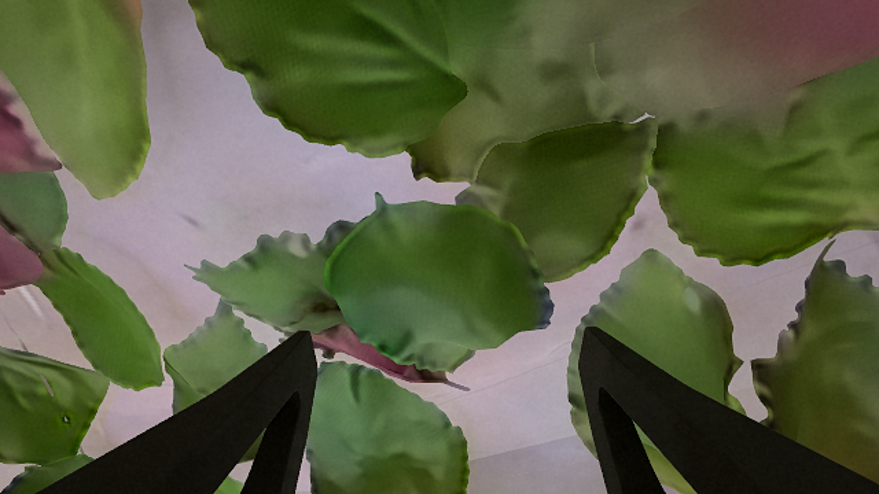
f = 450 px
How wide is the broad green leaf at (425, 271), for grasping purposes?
roughly 6.0 cm
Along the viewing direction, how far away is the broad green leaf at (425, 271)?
The broad green leaf at (425, 271) sits about 11.9 cm away.
